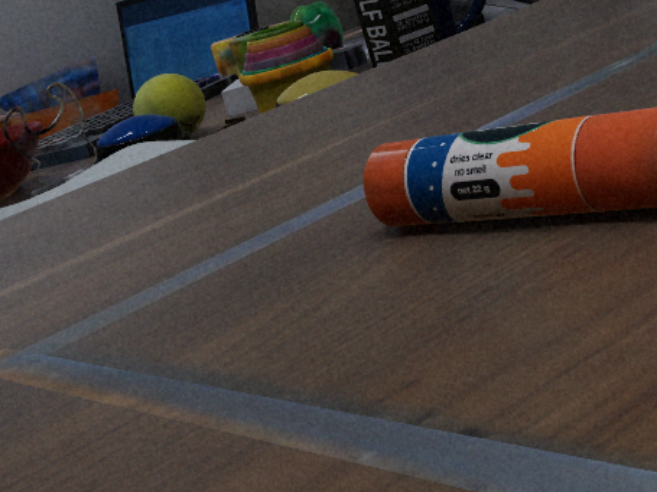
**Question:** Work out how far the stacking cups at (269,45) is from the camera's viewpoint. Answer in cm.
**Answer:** 106.4 centimeters.

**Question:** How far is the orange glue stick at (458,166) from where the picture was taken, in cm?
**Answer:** 36.9 centimeters.

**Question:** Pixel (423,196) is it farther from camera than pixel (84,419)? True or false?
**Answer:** True.

